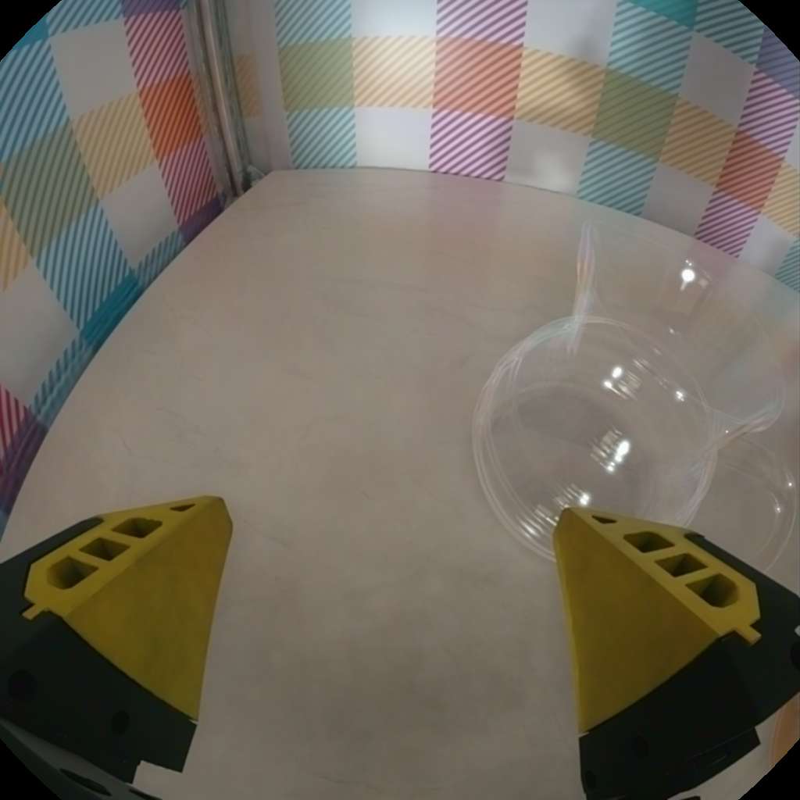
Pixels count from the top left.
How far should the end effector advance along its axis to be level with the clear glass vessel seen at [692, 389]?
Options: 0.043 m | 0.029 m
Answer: 0.043 m
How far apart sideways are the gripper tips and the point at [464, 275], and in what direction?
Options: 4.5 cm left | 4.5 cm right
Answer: 4.5 cm right
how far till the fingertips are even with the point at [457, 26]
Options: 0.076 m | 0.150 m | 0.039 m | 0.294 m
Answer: 0.294 m
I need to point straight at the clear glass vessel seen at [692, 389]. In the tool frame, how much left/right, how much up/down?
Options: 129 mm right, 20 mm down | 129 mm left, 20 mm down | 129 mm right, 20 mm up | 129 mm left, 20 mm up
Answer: 129 mm right, 20 mm up
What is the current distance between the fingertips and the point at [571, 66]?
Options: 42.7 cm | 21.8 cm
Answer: 42.7 cm
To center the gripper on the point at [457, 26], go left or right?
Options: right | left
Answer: right
